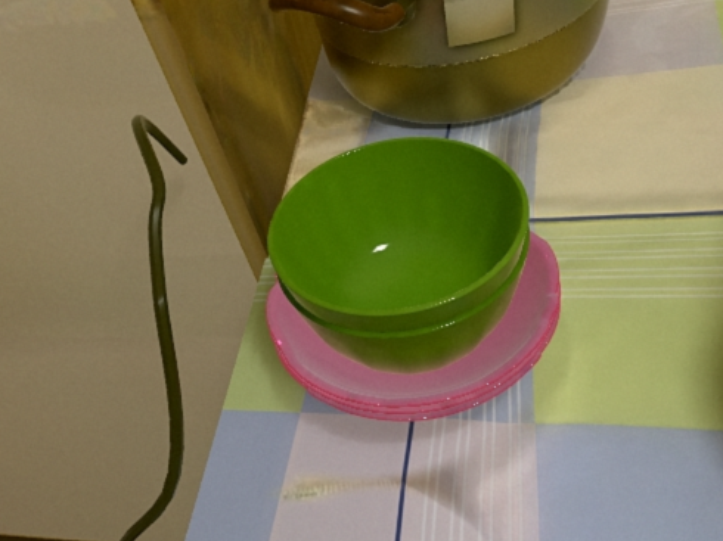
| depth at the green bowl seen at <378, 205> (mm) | 493 |
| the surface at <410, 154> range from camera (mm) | 474 |
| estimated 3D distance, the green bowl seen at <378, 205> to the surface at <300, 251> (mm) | 68 |
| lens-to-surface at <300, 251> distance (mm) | 461 |
